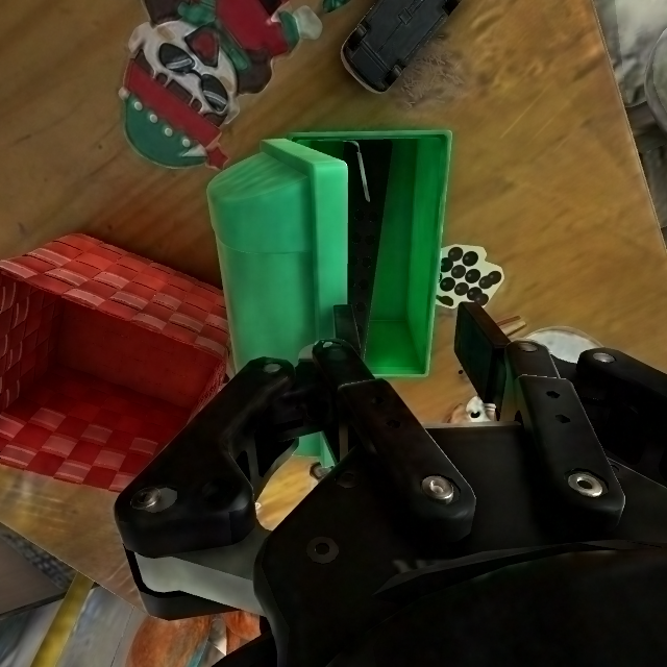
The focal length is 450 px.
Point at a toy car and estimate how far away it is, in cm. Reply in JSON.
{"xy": [375, 66], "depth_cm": 22.6}
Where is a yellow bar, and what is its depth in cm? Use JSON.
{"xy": [62, 630], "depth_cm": 134.1}
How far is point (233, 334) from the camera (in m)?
0.192
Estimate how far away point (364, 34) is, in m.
0.222
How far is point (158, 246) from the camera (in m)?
0.295
